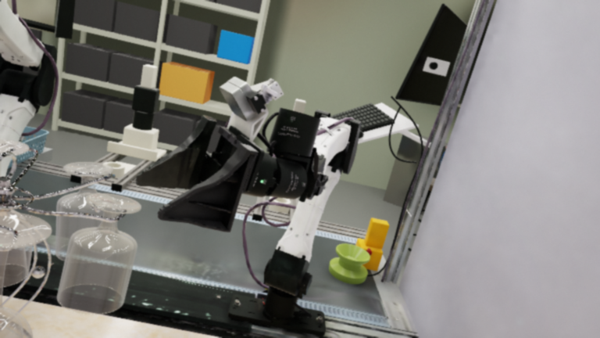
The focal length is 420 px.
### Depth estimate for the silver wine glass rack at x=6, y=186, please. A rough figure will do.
Around 44 cm

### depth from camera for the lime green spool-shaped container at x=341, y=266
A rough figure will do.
Around 110 cm

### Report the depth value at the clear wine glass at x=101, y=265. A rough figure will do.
Around 43 cm

